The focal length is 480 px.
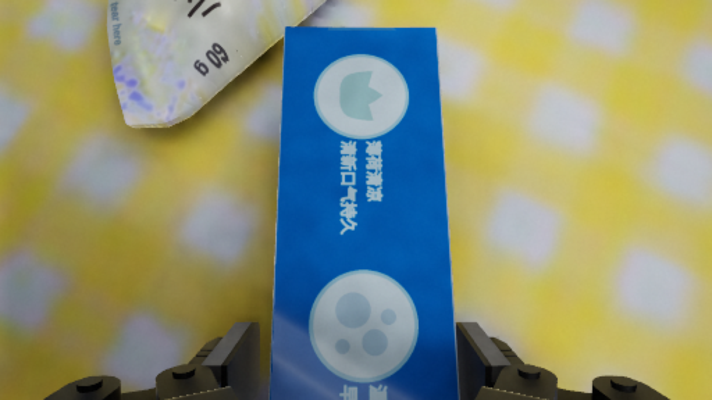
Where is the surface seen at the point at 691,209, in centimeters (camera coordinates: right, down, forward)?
(13.6, 0.4, 19.2)

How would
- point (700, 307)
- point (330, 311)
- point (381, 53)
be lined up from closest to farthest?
point (330, 311) → point (381, 53) → point (700, 307)

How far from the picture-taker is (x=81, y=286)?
0.18m

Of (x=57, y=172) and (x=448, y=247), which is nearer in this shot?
(x=448, y=247)

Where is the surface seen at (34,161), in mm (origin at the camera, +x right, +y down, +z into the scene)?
(-131, -16, 194)

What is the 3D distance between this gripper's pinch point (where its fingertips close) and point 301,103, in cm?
8.2

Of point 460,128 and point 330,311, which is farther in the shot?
point 460,128

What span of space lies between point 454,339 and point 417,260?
0.080 ft

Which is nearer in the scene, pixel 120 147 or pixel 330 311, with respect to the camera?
pixel 330 311

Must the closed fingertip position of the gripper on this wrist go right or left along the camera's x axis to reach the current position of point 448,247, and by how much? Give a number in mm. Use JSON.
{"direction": "right", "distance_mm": 27}

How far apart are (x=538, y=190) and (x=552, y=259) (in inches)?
1.10

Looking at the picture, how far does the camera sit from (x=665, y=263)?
0.610 feet

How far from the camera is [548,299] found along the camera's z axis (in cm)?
18.1

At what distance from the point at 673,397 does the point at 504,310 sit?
0.07 meters

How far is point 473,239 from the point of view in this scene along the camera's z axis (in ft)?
0.61

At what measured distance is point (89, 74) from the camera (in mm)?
205

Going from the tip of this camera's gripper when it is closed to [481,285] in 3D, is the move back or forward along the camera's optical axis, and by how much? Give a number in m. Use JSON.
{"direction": "forward", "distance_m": 0.030}

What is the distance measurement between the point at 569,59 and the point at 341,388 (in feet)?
0.56

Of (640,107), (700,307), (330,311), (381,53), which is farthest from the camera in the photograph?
(640,107)

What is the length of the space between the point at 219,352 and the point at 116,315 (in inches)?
2.96

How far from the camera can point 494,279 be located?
0.601ft

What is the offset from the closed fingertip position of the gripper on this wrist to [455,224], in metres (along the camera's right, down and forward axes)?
(0.039, -0.039, 0.037)

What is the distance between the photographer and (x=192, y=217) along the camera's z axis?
0.617 feet

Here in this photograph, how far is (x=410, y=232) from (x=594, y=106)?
0.12 m

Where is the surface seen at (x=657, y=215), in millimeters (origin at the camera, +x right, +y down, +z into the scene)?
(121, 6, 191)

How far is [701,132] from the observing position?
0.20 metres

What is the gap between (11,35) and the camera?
21.0 cm
